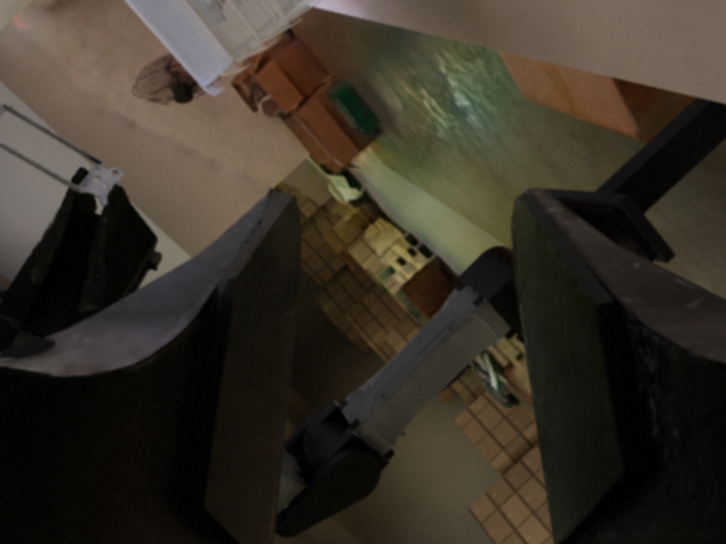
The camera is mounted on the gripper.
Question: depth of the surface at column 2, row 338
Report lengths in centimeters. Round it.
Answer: 60 cm.

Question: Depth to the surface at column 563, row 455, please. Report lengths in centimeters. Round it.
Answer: 11 cm.

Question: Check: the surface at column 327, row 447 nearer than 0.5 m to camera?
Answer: Nope.

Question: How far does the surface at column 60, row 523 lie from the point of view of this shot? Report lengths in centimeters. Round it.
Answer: 5 cm.

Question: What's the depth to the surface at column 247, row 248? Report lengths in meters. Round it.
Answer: 0.11 m.

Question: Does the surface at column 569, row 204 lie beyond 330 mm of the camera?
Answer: Yep.

